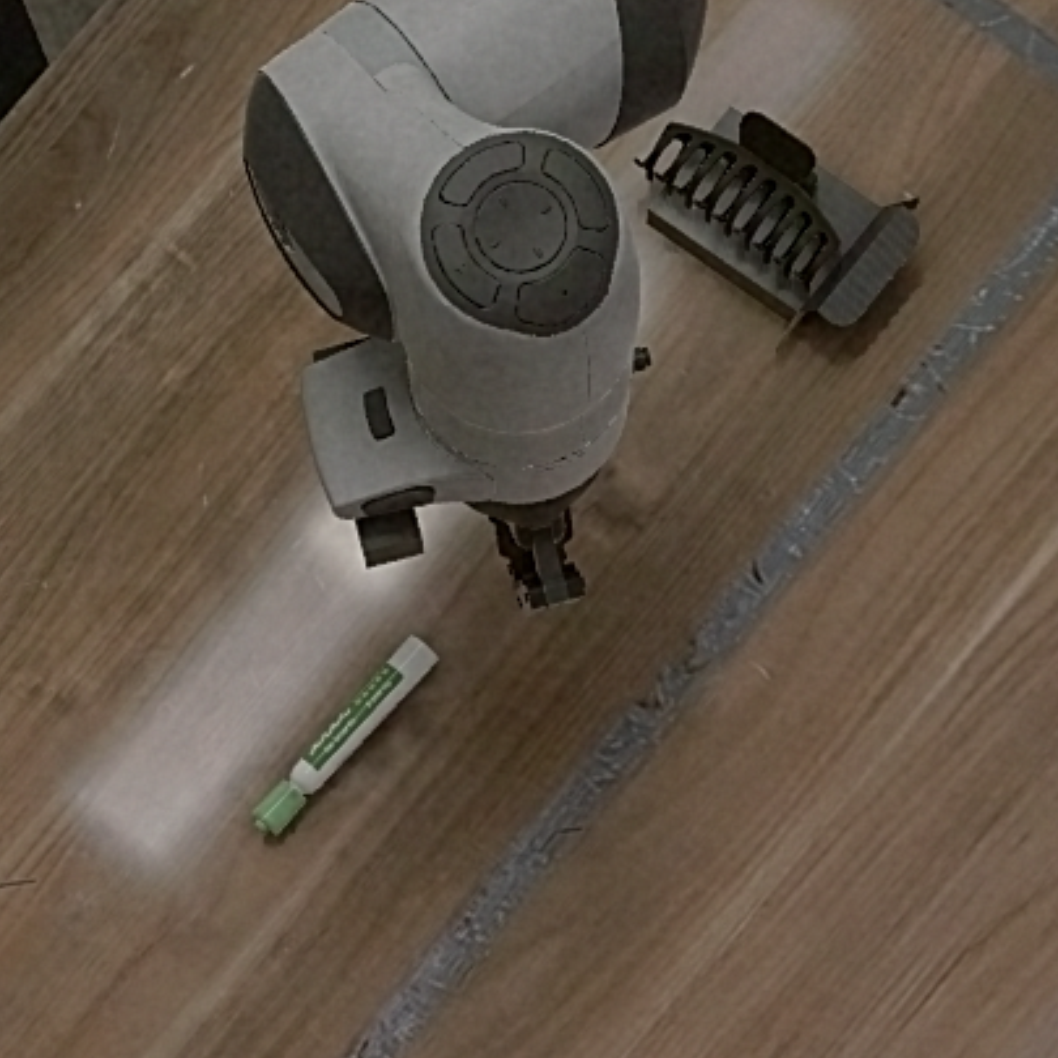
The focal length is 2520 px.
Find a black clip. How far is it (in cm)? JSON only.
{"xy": [795, 165], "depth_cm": 122.8}
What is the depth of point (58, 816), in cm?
128.5
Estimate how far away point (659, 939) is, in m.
1.230
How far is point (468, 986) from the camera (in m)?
1.241
